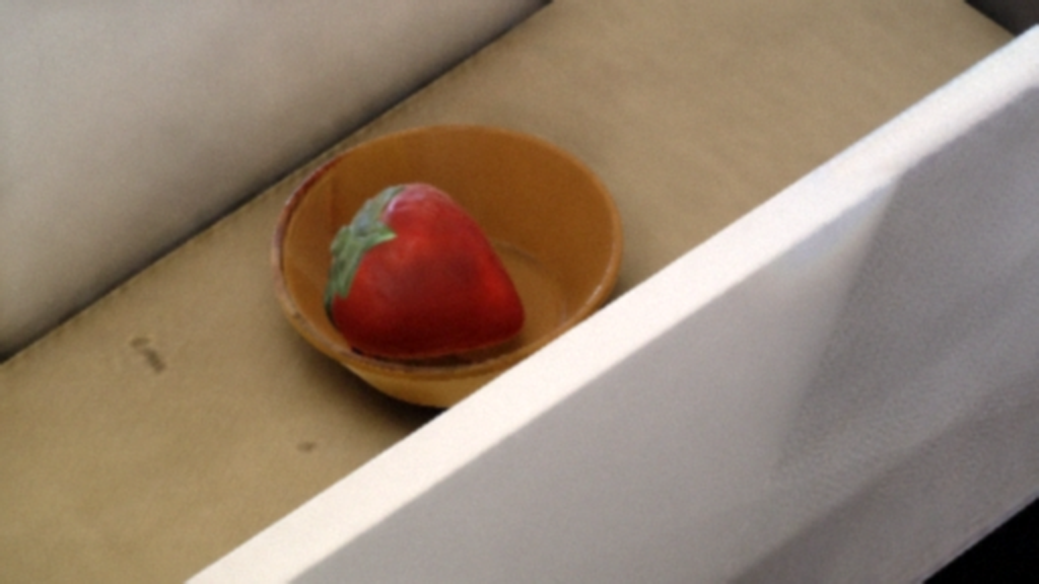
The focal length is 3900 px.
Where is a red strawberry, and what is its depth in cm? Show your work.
Location: (386, 274)
Edges: (330, 322), (489, 243)
Size in the image = √((489 - 330)² + (322 - 243)²) = 178 px
Physical size ≈ 3.9 cm
Depth = focal length × physical size / size in the image = 3900 × 3.9 / 178 = 85.4 cm
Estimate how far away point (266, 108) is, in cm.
91.1
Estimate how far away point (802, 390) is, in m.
0.821
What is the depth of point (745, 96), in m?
0.932
